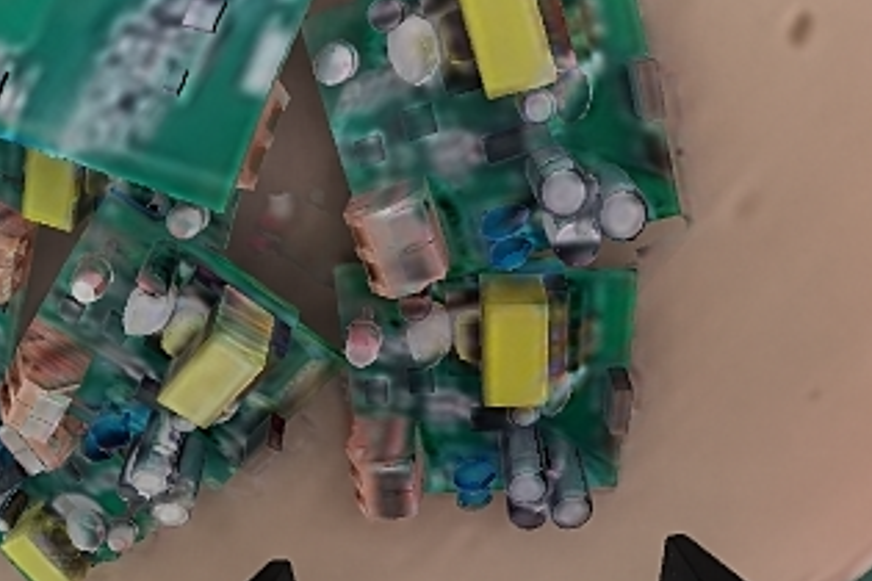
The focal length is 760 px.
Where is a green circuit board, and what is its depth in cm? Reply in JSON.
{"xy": [438, 419], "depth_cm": 13.2}
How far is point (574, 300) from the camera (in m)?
0.122
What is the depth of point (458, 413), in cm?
13.2
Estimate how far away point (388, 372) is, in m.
0.127
